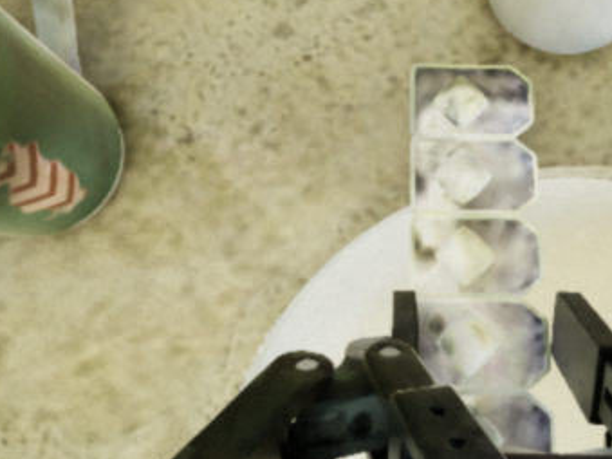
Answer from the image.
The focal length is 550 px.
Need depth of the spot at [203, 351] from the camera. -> approximately 24.1 cm
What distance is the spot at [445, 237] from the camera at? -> approximately 18.0 cm
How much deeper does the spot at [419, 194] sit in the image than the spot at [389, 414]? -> approximately 8.4 cm
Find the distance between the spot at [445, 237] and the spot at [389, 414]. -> approximately 9.1 cm
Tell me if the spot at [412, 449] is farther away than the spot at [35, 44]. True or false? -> false
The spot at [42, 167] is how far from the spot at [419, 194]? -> approximately 12.9 cm
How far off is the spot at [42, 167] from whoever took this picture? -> approximately 20.2 cm
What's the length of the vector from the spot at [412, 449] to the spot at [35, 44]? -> approximately 18.6 cm
